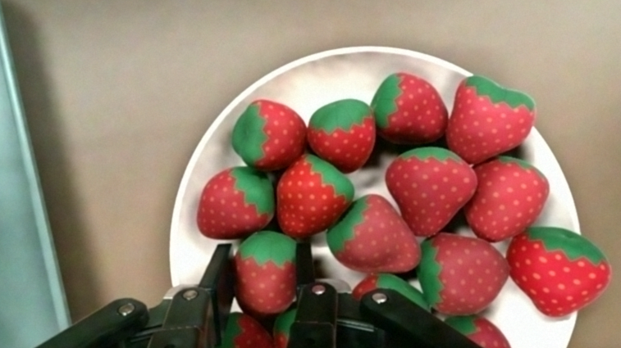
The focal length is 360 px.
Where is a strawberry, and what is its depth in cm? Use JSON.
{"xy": [268, 267], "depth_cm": 14.1}
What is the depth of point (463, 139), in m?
0.16
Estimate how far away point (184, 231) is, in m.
0.17
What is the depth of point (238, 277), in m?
0.15
